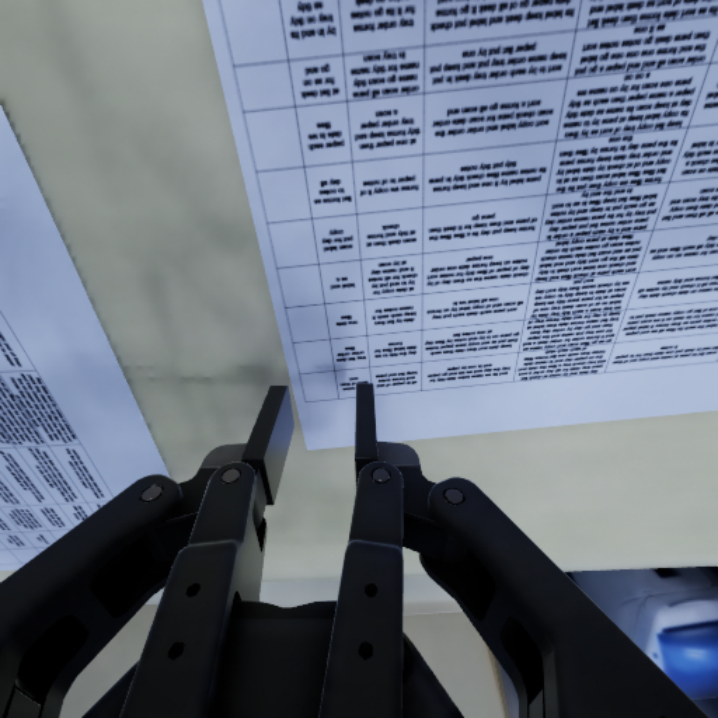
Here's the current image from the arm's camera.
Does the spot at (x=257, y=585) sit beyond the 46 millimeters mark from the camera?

Yes.

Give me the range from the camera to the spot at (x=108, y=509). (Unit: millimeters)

79 millimeters.

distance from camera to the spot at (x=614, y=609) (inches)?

43.4 inches.

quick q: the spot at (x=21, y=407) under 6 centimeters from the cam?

No.

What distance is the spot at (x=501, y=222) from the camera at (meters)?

0.121 meters.

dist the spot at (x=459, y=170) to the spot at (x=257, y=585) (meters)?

0.138 meters.

